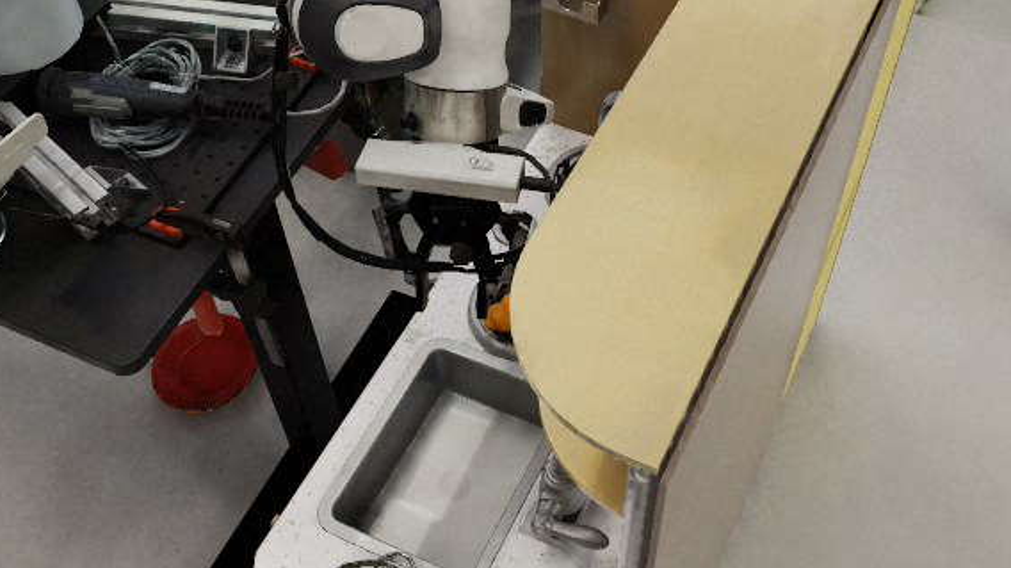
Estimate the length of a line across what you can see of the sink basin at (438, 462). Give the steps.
Real size: about 23.0 cm
Opposite edges: (396, 551), (497, 358)
Size in pixels = sqrt((497 - 396)^2 + (551 - 358)^2) = 218 px
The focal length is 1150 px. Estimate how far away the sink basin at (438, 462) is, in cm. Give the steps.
Depth = focal length * real size / size in pixels = 1150 * 23.0 / 218 = 121.3 cm
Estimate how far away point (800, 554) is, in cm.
173.9
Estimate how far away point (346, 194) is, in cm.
214.6
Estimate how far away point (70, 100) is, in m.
1.21
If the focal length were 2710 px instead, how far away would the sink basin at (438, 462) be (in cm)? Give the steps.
Depth = focal length * real size / size in pixels = 2710 * 23.0 / 218 = 285.9 cm
